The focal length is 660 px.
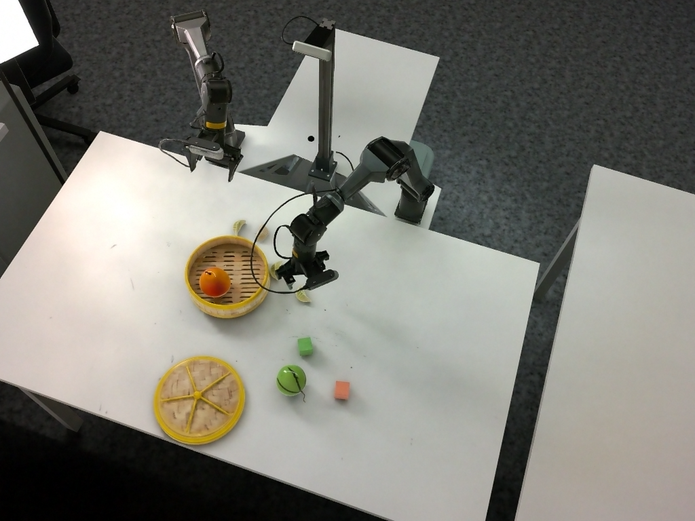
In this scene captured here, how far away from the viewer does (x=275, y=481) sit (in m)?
2.281

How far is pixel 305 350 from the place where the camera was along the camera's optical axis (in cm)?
168.9

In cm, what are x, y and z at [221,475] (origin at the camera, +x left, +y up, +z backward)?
(43.4, -74.2, -228.3)

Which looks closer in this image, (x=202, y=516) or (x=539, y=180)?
(x=202, y=516)

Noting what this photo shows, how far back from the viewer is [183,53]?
3.248 m

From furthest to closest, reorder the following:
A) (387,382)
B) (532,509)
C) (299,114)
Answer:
(299,114) → (387,382) → (532,509)

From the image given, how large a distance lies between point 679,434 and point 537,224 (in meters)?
1.329

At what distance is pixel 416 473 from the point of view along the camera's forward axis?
1585 mm

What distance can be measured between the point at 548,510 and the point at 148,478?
1.362 meters

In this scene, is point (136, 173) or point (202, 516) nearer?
point (136, 173)

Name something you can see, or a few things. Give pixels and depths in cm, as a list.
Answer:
- bamboo steamer lid (216,399): 162.0 cm
- green toy watermelon (294,378): 160.9 cm
- orange pear (215,276): 169.2 cm

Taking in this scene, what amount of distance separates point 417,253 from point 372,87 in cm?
66.1

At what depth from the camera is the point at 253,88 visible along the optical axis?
3.158 m

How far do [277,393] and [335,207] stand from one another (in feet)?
1.642

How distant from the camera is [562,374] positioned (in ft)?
5.670

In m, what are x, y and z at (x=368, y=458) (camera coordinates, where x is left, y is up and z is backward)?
(-0.050, -0.478, -1.596)

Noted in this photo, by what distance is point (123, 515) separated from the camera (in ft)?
7.240

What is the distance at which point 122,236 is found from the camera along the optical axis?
1866mm
